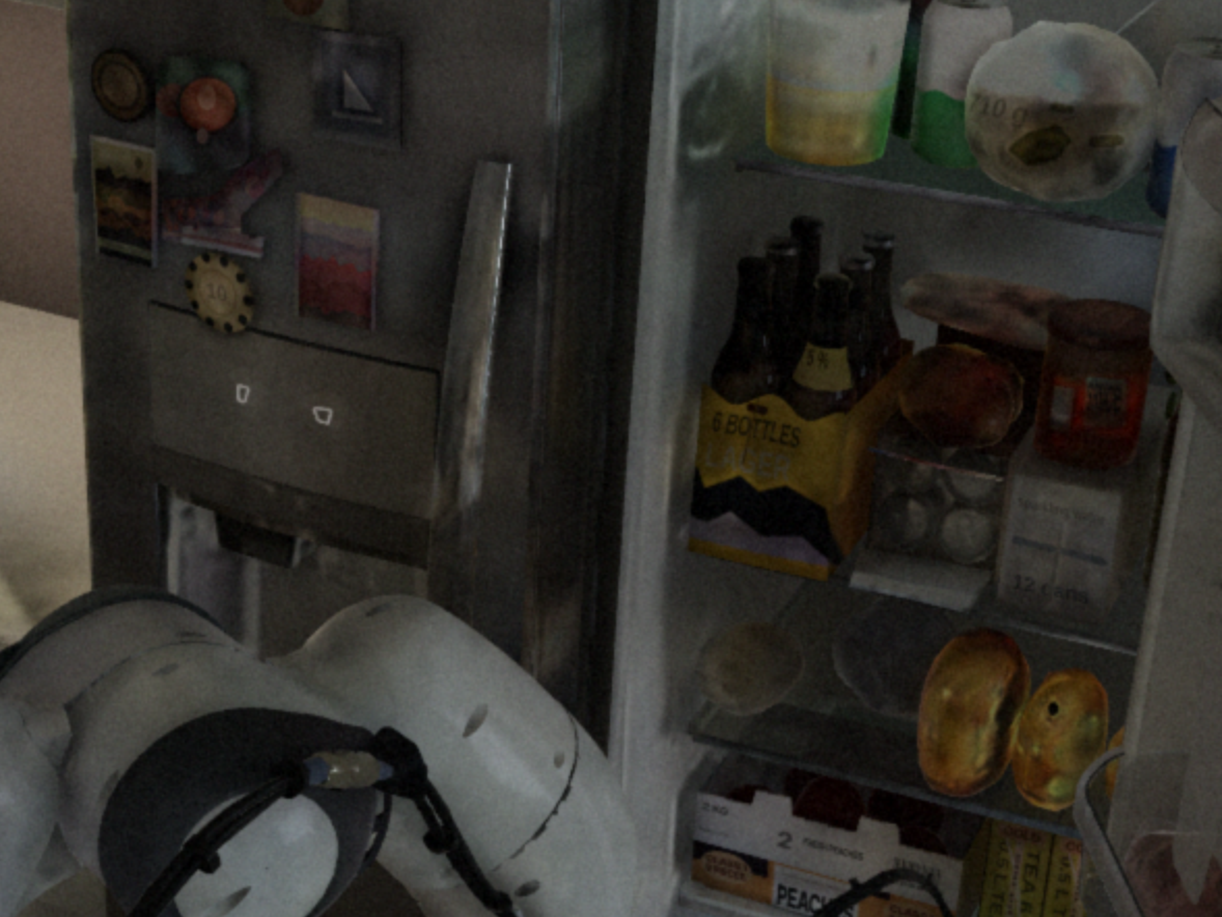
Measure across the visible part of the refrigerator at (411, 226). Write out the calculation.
Physical size ≈ 41.6 cm
Edges: (74, 226), (617, 226)
Apparent size = 617 - 74 = 543 px
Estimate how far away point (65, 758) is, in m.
0.99
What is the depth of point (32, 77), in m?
2.64
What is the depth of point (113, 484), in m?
1.87
